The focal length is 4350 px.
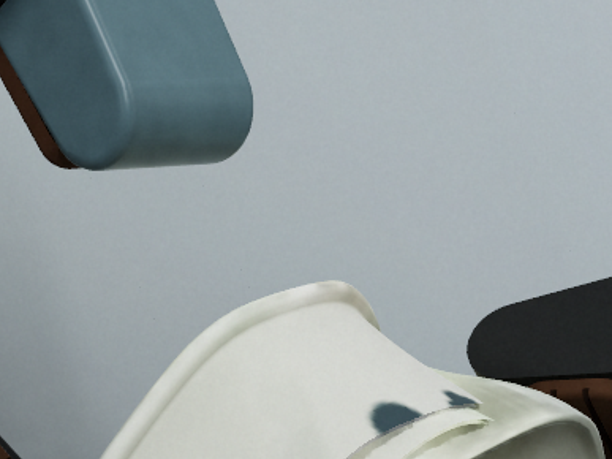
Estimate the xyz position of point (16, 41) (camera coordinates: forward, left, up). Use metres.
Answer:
(0.484, 0.032, 0.021)

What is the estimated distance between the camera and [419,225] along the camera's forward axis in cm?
71.7

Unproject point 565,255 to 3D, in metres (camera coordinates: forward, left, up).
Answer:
(0.721, -0.043, -0.004)

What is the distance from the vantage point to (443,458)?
1.572 feet

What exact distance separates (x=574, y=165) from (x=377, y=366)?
244 mm

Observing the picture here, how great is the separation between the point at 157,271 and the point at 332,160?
3.6 centimetres

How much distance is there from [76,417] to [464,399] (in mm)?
216

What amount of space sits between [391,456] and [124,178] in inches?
9.31

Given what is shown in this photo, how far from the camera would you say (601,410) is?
50.4 centimetres

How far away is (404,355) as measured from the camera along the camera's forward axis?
0.493 metres

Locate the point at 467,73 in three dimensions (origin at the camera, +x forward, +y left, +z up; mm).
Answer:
(726, -27, 26)

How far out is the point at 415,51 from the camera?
2.378 ft

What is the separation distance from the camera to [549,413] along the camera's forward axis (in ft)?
1.610

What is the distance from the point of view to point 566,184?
725 mm

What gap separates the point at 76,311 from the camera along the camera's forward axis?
0.701 m

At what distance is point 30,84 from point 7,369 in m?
0.217

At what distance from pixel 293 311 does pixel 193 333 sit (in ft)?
0.702

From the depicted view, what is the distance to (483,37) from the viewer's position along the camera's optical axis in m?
0.728
